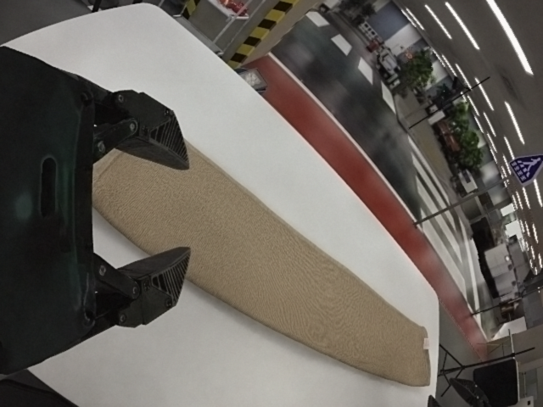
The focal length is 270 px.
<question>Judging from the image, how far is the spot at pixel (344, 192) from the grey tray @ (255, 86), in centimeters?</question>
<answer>That's roughly 164.6 cm.</answer>
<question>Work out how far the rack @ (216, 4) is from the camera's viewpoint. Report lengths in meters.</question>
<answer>Maybe 1.424 m.</answer>
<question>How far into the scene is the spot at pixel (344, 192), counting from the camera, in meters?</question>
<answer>Looks like 0.598 m.</answer>
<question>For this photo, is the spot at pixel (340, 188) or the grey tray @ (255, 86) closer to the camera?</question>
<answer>Pretty sure it's the spot at pixel (340, 188).</answer>
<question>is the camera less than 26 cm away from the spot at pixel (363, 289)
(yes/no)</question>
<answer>no</answer>
